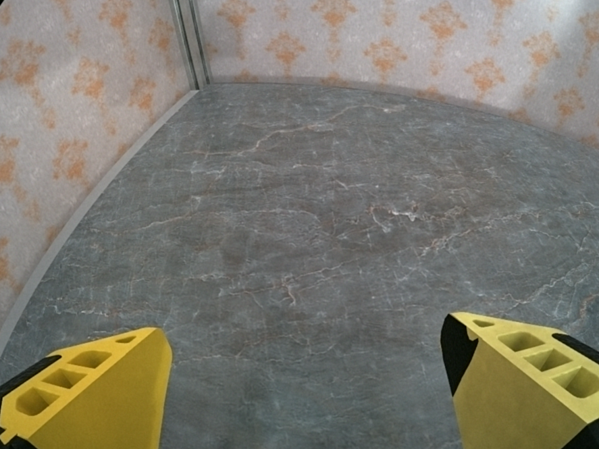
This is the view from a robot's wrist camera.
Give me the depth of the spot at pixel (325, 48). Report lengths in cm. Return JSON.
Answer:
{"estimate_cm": 39}
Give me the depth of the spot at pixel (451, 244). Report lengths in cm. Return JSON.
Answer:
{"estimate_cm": 21}
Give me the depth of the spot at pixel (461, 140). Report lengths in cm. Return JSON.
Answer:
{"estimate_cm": 30}
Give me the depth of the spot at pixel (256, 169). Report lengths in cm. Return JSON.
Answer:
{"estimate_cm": 28}
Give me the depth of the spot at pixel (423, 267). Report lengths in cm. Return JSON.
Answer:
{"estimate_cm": 20}
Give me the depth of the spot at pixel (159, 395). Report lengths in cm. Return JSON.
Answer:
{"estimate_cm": 8}
